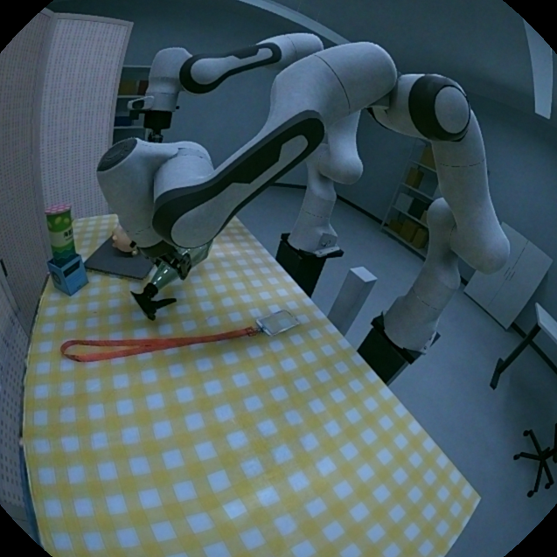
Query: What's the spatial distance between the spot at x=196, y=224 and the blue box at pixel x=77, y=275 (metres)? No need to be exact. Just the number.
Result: 0.45
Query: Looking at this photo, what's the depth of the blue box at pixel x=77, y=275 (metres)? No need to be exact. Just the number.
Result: 0.47
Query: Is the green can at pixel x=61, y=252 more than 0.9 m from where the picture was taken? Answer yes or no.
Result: no
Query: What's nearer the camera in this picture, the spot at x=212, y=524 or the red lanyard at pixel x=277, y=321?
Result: spot at x=212, y=524
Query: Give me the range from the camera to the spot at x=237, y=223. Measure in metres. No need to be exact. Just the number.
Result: 1.00
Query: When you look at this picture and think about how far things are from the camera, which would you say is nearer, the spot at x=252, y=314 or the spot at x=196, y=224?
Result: spot at x=196, y=224
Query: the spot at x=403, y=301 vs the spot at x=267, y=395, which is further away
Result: spot at x=403, y=301
